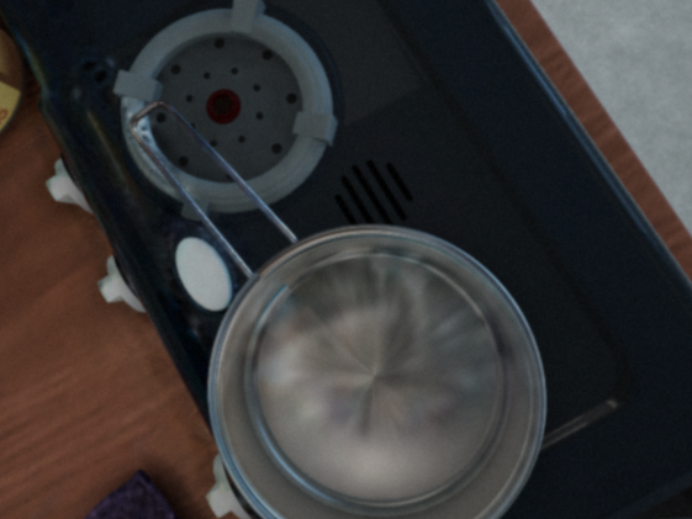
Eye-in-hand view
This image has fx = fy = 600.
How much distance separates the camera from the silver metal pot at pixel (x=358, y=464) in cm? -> 20.4 cm
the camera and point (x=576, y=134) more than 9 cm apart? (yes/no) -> yes
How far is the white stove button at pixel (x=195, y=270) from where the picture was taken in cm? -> 22.0 cm
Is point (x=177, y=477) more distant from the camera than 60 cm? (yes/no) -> no
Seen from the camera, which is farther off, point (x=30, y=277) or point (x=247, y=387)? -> point (x=30, y=277)
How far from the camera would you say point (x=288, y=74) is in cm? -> 22.1 cm
